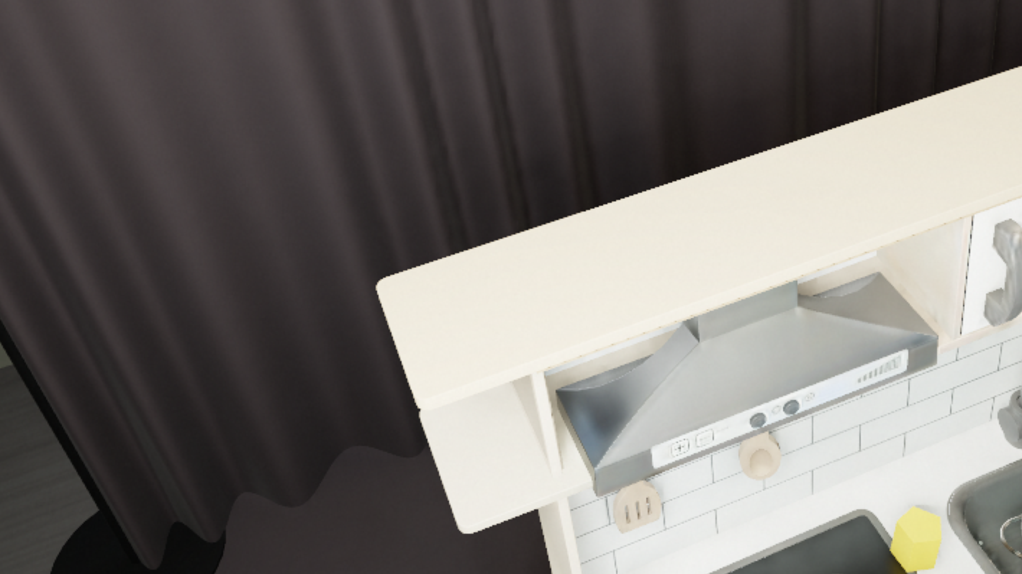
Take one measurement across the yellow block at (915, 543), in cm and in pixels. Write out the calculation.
Physical span ≈ 5.3 cm
Opposite edges: (910, 570), (923, 510)
Span in the image = √((923 − 910)² + (570 − 510)²) = 61 px
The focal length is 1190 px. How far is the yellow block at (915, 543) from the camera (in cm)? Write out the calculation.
Distance from the camera = focal length × physical span / span in the image = 1190 × 5.3 / 61 = 103.4 cm
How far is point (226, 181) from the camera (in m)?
1.557
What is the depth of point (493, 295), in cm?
79.3
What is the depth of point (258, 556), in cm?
178.4
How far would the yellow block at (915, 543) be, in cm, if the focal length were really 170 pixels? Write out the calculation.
Distance from the camera = focal length × physical span / span in the image = 170 × 5.3 / 61 = 14.8 cm
